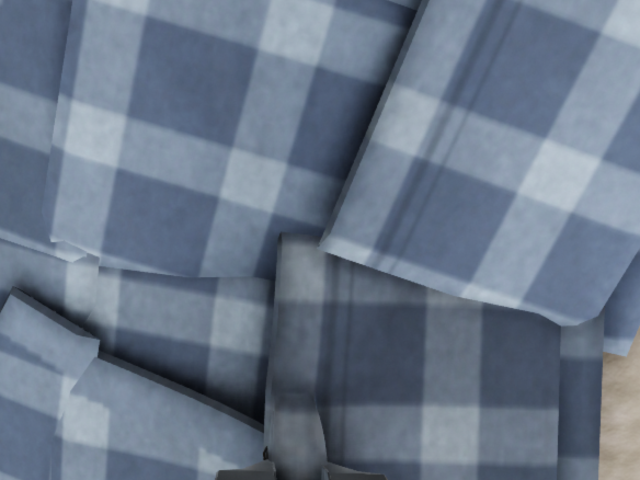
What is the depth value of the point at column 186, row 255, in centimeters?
Roughly 23.5 cm
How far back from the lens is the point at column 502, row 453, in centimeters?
Roughly 22.8 cm
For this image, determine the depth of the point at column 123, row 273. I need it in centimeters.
Roughly 24.0 cm
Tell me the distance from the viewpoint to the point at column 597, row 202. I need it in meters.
Roughly 0.213 m
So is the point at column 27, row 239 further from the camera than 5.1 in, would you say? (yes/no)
Yes
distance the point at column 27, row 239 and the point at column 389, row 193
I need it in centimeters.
Roughly 9.8 cm
